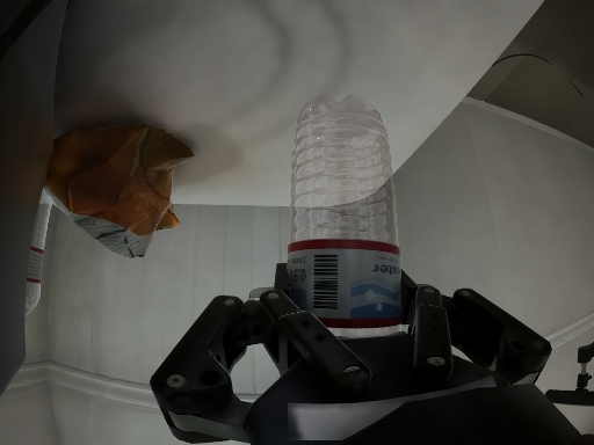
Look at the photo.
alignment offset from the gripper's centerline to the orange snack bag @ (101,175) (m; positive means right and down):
(-0.174, -0.065)
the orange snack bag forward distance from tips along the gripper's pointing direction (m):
0.030
